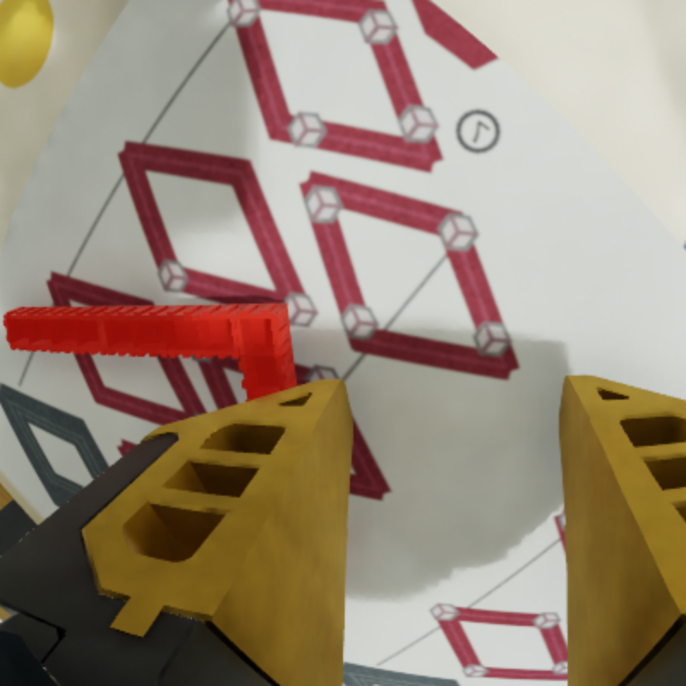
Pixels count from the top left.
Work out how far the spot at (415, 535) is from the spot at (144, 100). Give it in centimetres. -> around 11.1 cm
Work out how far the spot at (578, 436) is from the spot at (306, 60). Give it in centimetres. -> around 8.2 cm
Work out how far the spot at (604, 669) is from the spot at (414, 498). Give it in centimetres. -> around 6.2 cm
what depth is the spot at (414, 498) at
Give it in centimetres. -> around 11.0 cm
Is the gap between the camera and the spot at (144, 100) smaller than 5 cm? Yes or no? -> no
